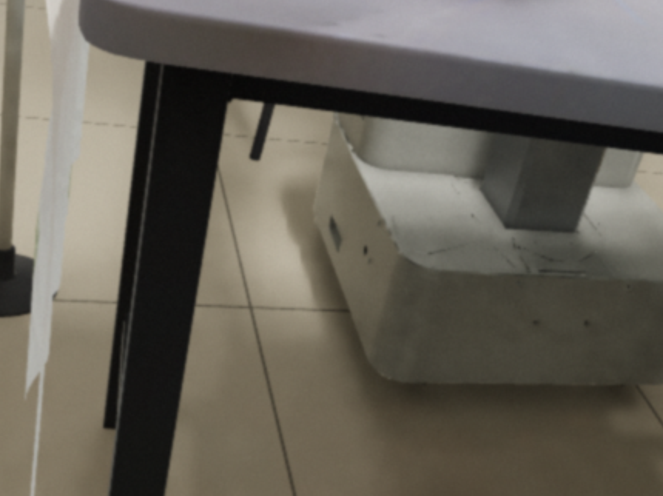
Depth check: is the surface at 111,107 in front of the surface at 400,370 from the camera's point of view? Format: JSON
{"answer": false}

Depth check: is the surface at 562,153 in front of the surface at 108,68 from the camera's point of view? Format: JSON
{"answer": true}

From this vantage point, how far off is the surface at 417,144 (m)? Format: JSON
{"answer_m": 1.6}

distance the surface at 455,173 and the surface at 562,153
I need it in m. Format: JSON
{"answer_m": 0.2}

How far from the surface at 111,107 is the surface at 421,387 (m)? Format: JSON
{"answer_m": 1.0}

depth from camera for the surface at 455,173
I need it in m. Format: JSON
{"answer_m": 1.6}

